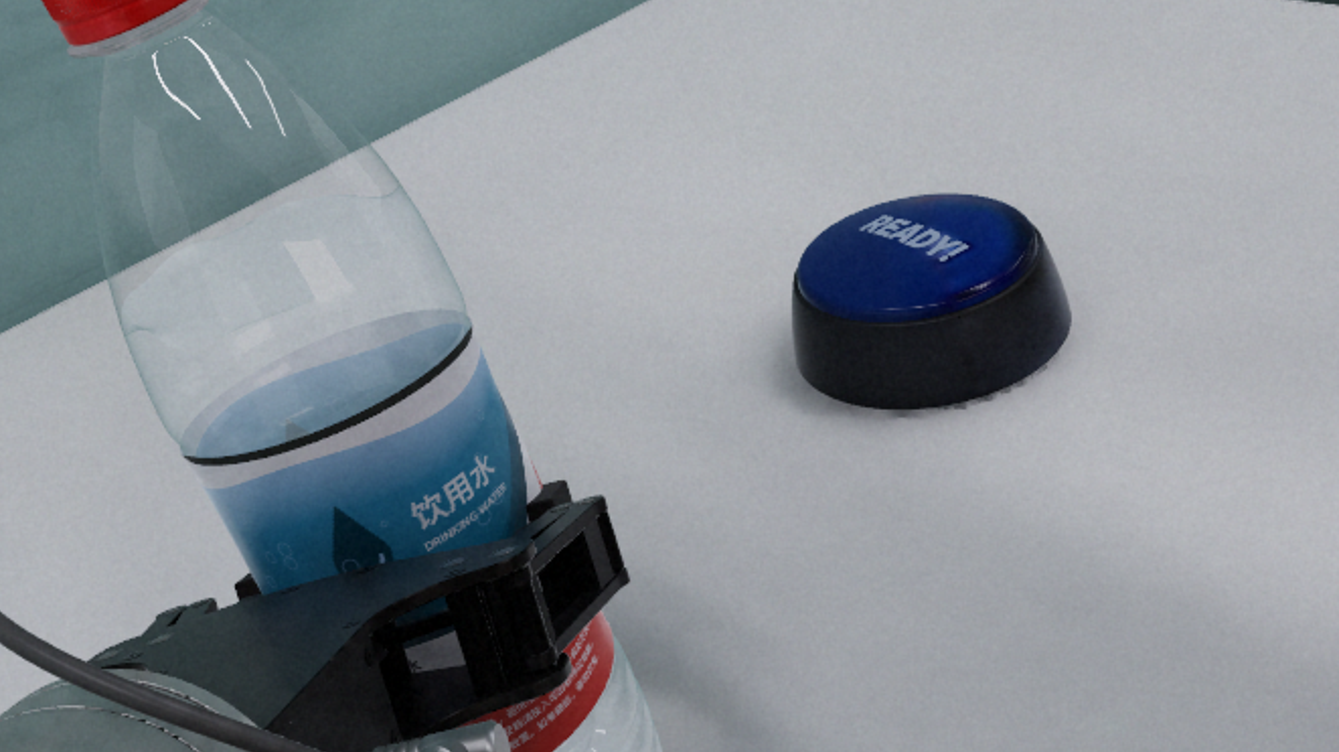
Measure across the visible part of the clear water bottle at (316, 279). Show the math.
Real span ≈ 6.4 cm
Edges: (136, 367), (427, 226)
Span in the image = √((427 − 136)² + (367 − 226)²) = 323 px
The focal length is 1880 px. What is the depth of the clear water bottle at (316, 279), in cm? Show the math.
Depth = focal length × real span ÷ span in the image = 1880 × 6.4 ÷ 323 = 37.3 cm
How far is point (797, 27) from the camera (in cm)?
88.4
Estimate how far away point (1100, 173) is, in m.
0.676
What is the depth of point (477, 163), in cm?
83.3
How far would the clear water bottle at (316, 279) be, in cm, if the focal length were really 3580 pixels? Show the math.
Depth = focal length × real span ÷ span in the image = 3580 × 6.4 ÷ 323 = 70.9 cm
